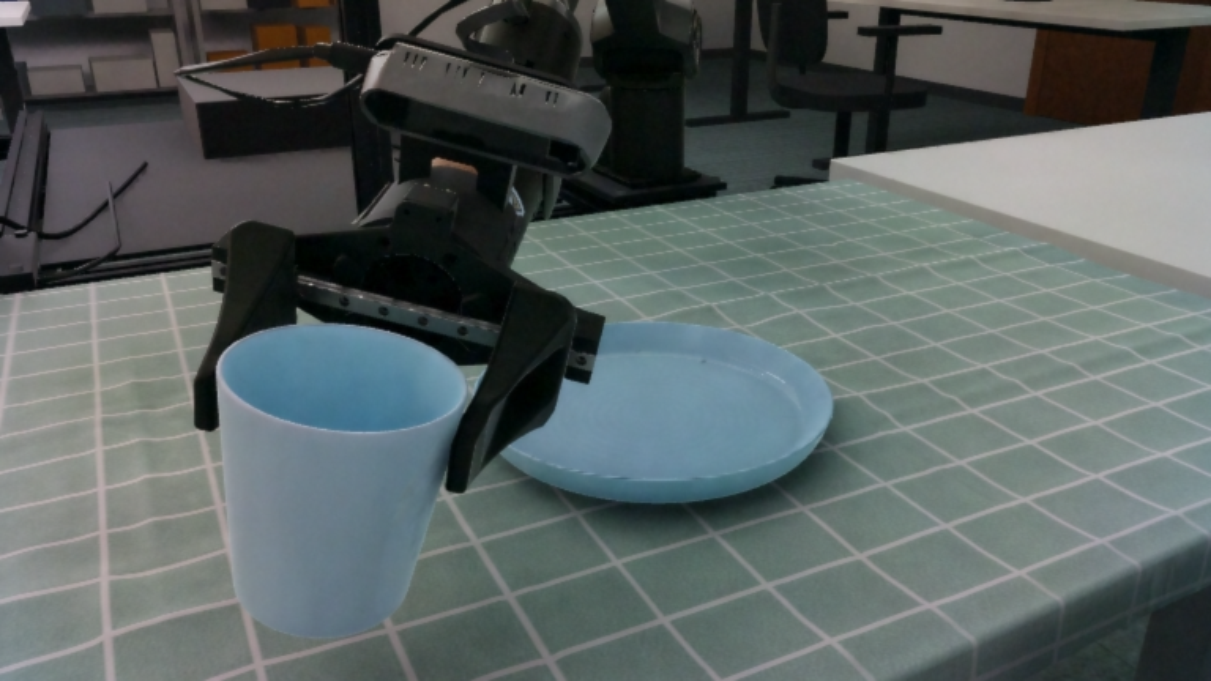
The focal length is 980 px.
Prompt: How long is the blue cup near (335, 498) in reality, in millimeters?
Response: Around 102 millimeters.

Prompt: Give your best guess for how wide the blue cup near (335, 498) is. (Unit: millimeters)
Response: Around 64 millimeters.

